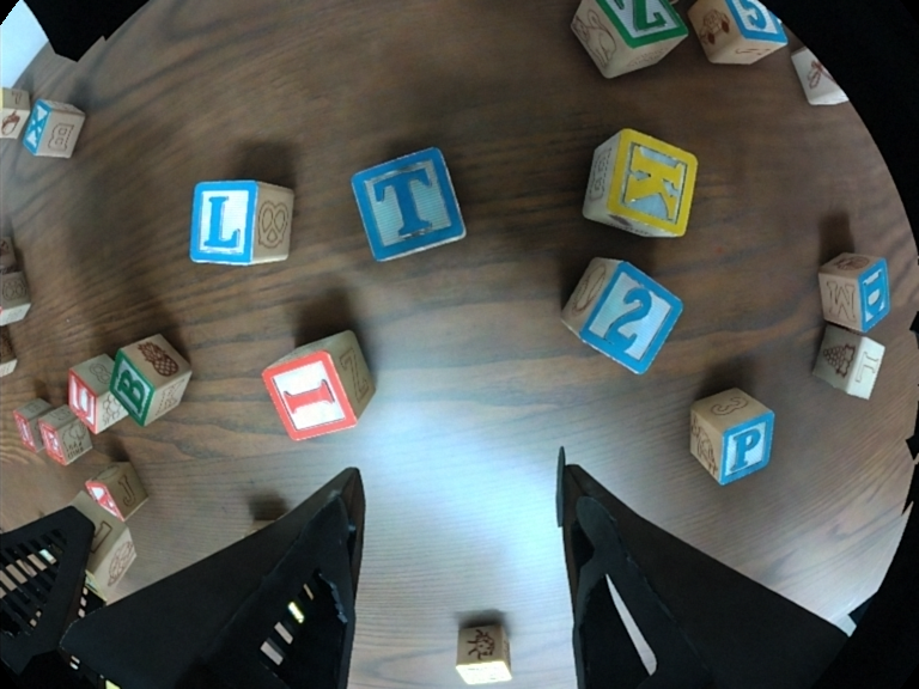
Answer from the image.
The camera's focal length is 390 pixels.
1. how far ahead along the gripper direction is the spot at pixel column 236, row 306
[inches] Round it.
Estimated 3 in.
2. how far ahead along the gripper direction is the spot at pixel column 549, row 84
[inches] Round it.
Estimated 3 in.
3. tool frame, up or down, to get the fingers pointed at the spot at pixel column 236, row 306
It's up.
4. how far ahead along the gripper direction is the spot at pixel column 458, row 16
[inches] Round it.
Estimated 4 in.
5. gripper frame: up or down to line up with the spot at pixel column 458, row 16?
The gripper should go up.
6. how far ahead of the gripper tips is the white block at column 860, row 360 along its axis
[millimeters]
Close to 34 mm.
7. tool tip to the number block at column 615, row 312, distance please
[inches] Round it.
Distance is 3 in.
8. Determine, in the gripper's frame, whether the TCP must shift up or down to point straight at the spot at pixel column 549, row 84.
Move the gripper up.
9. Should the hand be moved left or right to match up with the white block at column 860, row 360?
I'm going with right.
